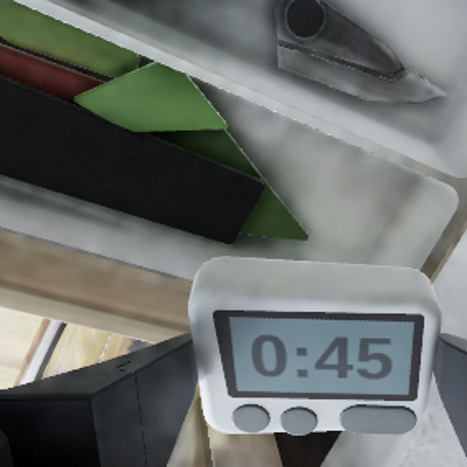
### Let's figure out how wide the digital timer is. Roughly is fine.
7cm

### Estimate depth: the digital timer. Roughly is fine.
17cm

